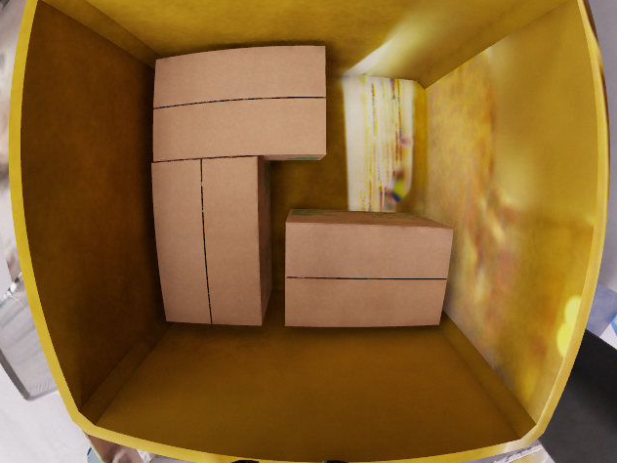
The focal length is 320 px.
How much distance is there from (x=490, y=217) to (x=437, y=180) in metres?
0.127

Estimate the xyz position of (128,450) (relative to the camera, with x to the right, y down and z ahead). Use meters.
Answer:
(-0.533, 0.639, 0.671)

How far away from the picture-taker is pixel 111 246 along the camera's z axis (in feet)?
0.808

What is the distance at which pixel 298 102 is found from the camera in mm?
288

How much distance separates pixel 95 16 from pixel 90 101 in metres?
0.074

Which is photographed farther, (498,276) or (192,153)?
(192,153)

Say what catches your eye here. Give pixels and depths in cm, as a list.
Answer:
- brown cardboard box (266, 130): 29.2 cm

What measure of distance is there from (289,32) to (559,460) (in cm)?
67.1

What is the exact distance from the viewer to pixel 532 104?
0.193 m

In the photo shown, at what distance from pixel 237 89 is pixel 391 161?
0.759ft

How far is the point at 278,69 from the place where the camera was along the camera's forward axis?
28.2 centimetres

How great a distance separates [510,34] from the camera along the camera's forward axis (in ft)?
0.659

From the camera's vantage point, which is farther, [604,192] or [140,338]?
[140,338]

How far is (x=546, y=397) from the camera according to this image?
0.165m

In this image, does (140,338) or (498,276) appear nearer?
(498,276)

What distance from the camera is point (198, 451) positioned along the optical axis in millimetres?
172

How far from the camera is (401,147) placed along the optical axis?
0.417 metres

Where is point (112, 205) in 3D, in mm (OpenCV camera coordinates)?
(-175, -26, 248)
